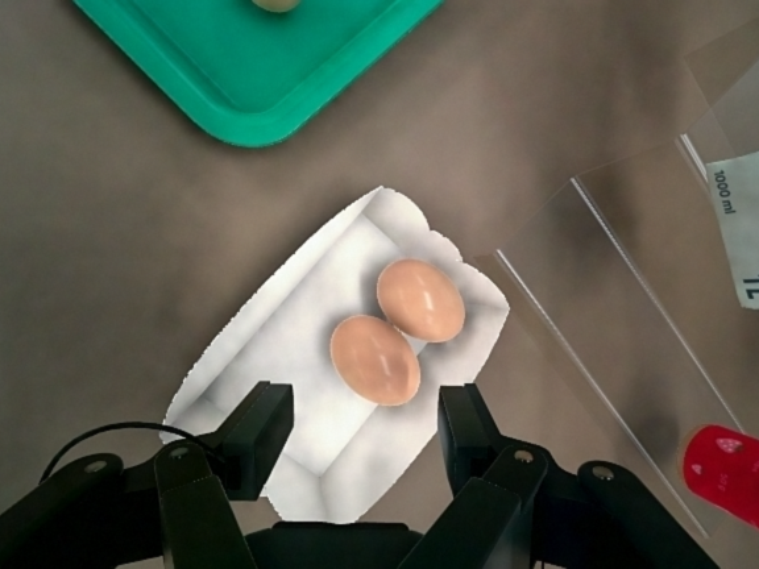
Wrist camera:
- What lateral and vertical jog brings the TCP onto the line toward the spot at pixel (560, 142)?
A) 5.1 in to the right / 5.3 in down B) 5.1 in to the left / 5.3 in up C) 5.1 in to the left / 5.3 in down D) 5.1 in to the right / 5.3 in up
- D)
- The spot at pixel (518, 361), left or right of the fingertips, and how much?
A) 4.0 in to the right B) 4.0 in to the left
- A)
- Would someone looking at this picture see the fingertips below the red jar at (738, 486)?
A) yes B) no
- B)
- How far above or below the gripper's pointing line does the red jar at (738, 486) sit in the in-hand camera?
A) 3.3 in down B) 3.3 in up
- A)
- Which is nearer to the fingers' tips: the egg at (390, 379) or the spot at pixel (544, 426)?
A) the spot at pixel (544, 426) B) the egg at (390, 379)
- B)
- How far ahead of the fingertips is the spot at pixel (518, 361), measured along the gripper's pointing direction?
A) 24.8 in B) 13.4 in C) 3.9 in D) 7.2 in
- C)
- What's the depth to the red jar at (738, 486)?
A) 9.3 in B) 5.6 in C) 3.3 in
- A)
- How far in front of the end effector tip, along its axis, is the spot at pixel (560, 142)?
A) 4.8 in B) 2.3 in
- A)
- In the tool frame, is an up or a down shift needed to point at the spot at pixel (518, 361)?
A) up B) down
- B)
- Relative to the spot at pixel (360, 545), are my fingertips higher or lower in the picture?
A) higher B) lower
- A)
